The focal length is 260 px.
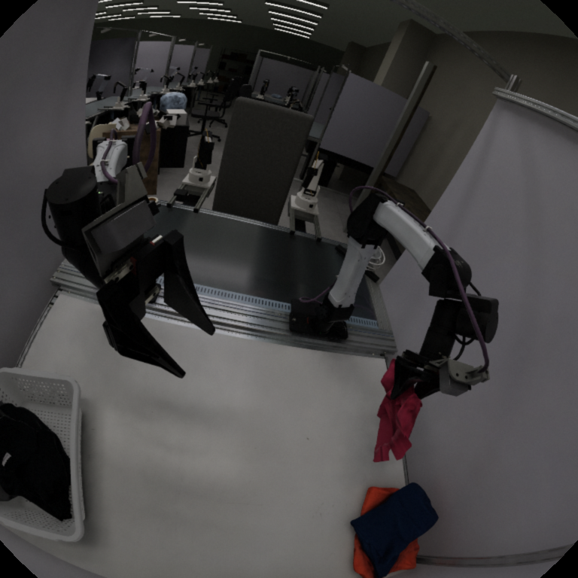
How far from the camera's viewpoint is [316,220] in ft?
4.18

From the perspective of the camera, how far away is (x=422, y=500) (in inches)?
18.28

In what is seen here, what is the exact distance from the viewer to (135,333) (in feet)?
0.70

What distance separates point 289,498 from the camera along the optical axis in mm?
476

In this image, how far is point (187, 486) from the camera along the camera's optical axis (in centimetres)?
43.3

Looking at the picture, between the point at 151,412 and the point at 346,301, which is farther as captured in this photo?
the point at 346,301

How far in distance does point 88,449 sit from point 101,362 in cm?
23.2

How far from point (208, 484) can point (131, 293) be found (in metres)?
0.47

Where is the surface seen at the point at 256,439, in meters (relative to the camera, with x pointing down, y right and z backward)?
(0.360, -0.079, -0.560)

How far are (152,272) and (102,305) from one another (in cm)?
7.4

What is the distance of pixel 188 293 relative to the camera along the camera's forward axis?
27.6cm

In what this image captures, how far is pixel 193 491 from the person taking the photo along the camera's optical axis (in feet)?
1.41

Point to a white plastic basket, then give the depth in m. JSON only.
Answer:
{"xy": [16, 392], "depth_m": 0.354}

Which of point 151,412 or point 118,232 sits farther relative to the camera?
point 151,412

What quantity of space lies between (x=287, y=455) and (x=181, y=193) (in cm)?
109.5

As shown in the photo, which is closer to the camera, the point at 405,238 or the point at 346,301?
the point at 405,238

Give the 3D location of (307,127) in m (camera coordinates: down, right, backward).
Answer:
(-0.868, 0.099, -1.235)

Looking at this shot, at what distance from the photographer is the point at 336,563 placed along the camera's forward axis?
0.37 metres
